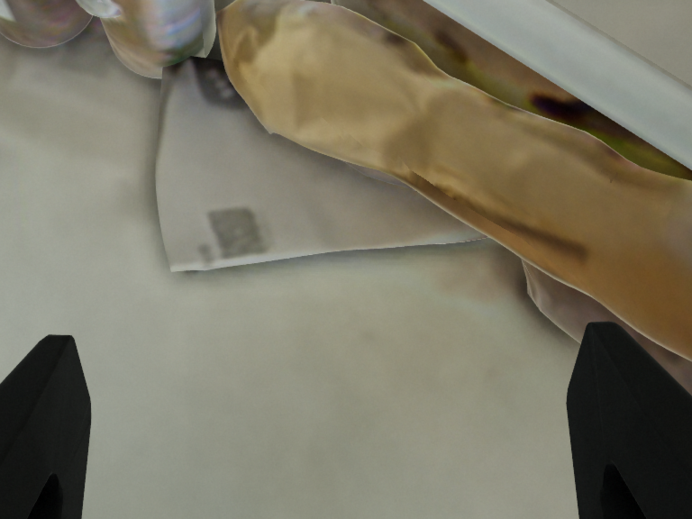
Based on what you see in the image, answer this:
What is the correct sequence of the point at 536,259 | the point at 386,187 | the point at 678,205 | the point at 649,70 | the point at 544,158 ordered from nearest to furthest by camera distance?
the point at 649,70 → the point at 678,205 → the point at 544,158 → the point at 536,259 → the point at 386,187

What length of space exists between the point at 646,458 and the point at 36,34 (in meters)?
0.379

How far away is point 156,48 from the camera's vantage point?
39.2 centimetres

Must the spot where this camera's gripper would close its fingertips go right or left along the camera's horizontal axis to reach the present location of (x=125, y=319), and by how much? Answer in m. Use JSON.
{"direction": "left", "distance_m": 0.089}

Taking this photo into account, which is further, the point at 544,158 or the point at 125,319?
the point at 125,319

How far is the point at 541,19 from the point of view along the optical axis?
0.158m

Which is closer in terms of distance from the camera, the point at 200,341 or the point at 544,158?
the point at 544,158

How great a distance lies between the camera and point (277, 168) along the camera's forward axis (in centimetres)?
39.7

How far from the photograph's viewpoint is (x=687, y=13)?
0.154 meters

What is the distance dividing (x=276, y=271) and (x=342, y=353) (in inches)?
1.76

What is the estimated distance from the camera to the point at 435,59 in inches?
14.25

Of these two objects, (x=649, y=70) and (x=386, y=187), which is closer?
(x=649, y=70)

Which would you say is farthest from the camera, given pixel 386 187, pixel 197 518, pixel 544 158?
pixel 386 187

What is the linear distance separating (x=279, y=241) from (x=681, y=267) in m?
0.167

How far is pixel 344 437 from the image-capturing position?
0.384m

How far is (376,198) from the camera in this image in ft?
1.305

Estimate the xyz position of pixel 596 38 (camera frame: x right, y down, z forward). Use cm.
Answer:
(4.0, -3.5, 15.4)

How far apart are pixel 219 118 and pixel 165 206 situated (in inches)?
1.76

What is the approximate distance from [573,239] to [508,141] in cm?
3.9

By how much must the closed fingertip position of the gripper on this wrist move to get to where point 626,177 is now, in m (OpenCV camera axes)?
(0.090, -0.037, 0.190)

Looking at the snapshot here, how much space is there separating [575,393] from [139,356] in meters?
0.301

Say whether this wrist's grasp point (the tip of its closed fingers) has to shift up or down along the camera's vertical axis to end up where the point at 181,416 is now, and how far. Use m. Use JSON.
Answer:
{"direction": "down", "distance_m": 0.052}

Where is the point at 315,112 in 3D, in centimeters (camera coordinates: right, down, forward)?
(-1.2, -5.7, 36.8)

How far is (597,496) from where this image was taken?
0.328 ft

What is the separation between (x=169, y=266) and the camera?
38.8 cm

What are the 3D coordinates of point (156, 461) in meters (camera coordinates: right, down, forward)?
(-0.076, 0.081, 0.377)

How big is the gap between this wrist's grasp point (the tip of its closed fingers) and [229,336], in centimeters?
28.8
